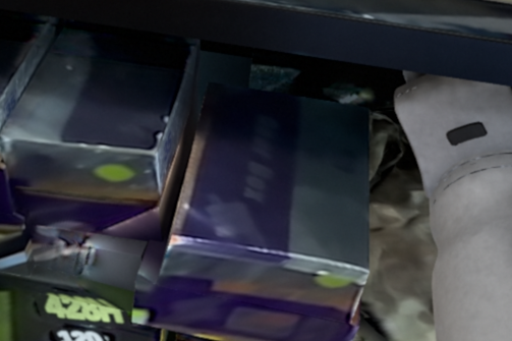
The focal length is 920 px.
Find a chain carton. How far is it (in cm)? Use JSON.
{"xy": [74, 322], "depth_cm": 59.4}
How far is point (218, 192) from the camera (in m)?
0.553
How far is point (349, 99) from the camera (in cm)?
75.6
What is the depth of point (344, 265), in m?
0.516
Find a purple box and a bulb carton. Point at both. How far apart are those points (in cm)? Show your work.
Purple box: pixel (149, 299), depth ≈ 55.4 cm
Bulb carton: pixel (88, 140), depth ≈ 53.4 cm
Offset in the image plane ≈ 10.2 cm
Depth offset = 55.4 - 53.4 = 2.0 cm
Distance = sqrt(offset in the image plane^2 + depth offset^2) = sqrt(10.2^2 + 2.0^2) = 10.4 cm
